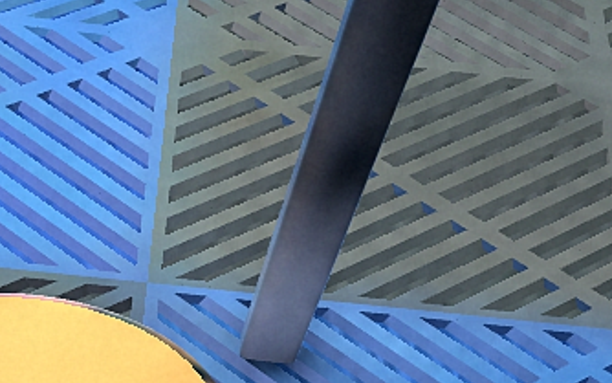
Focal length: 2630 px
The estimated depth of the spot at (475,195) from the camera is 44 in.
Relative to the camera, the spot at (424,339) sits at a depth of 40 in.
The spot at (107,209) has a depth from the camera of 42 in.
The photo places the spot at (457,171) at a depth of 44 in.
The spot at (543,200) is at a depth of 44 in.
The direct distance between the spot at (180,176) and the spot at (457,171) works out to 5 in.
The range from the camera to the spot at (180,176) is 43 in.
